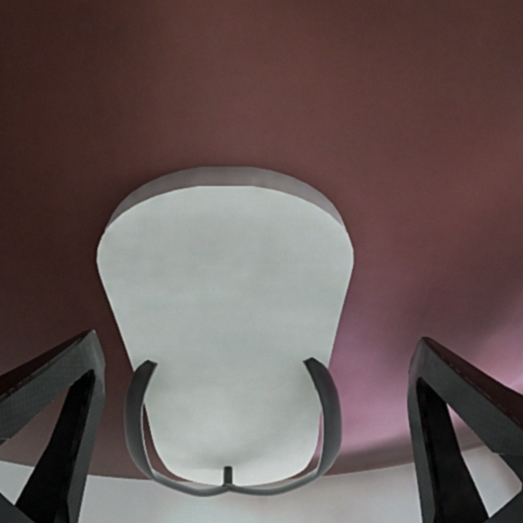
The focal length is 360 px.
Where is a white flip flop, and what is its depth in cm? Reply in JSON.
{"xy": [181, 275], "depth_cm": 10.4}
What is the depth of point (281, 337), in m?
0.13
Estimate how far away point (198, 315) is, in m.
0.12
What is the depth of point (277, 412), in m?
0.17
